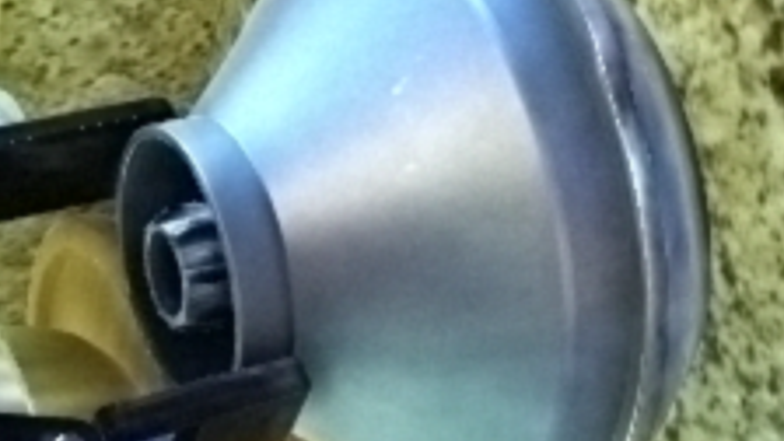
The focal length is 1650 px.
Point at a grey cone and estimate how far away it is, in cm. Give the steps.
Pixel: (463, 239)
Edges: (215, 77), (703, 335)
Apparent size = sqrt((703 - 215)**2 + (335 - 77)**2) = 552 px
Physical size ~ 10.2 cm
Depth = focal length * physical size / apparent size = 1650 * 10.2 / 552 = 30.5 cm
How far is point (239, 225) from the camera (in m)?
0.283
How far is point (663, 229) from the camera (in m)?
0.281
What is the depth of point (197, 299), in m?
0.298
